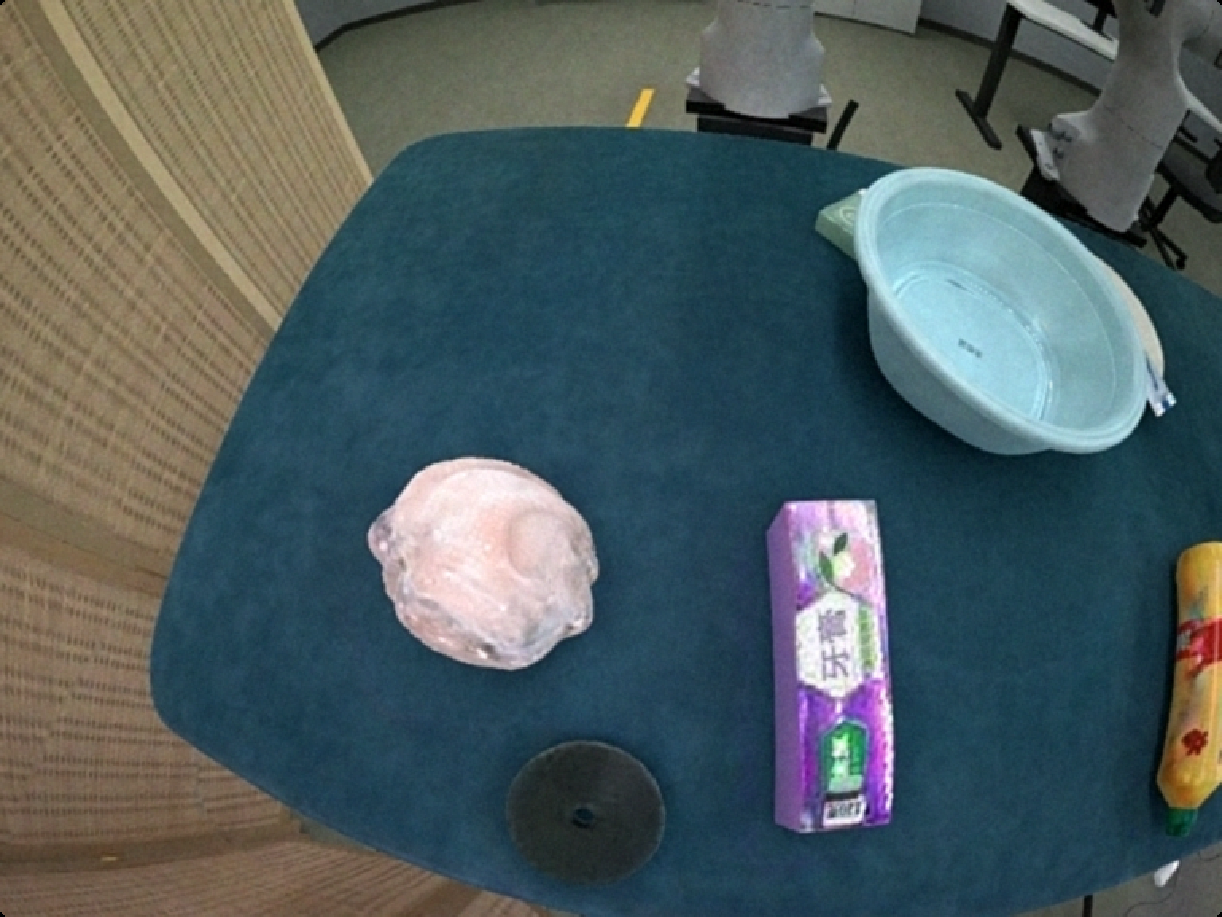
For the pink bath puff, the width is 4.4 inches.
Relative to the camera, the purple toothpaste carton sits at a depth of 8.8 inches.
The range from the camera to the black round disc is 9.6 inches.
Between the light blue basin and the pink bath puff, the lens is nearest to the pink bath puff.
